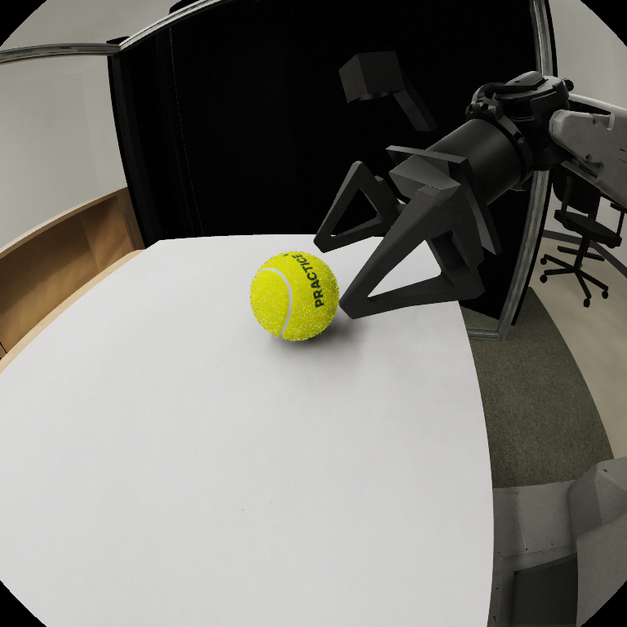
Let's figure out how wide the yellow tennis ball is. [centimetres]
6.3 centimetres
